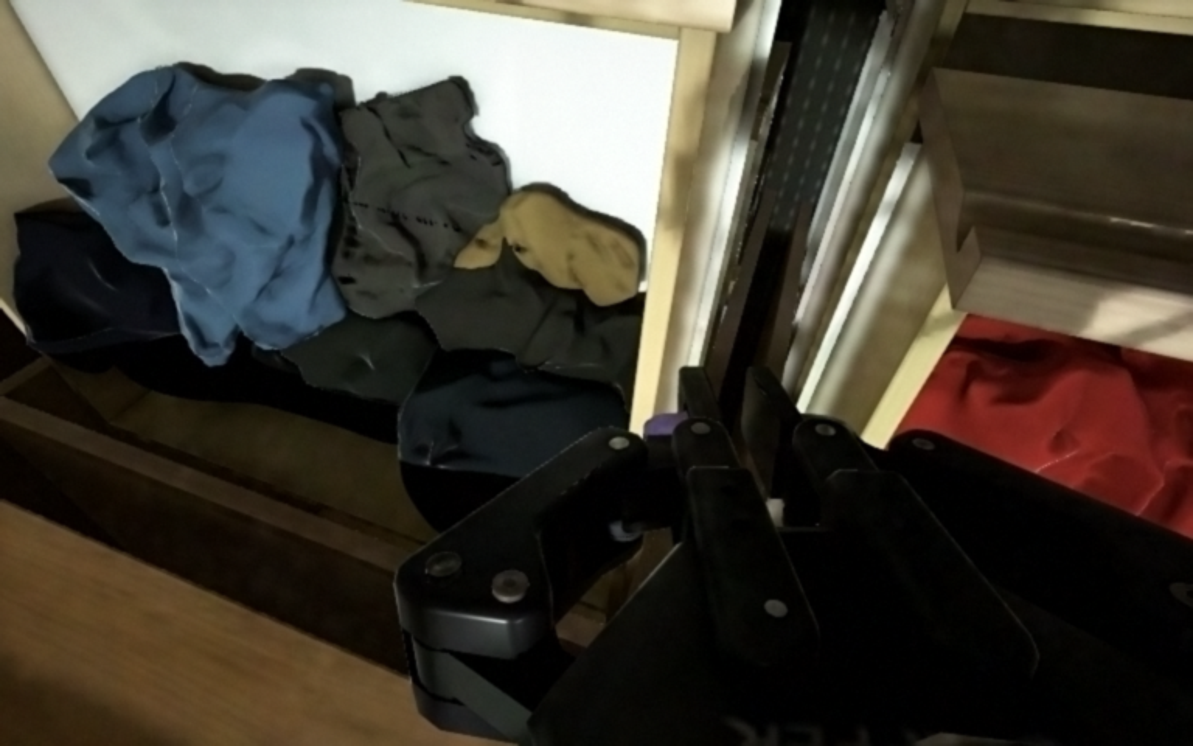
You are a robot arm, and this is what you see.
Input: I'm curious how wide the blue cloth at [272, 202] is. Give it in inches.
Output: 9.1in
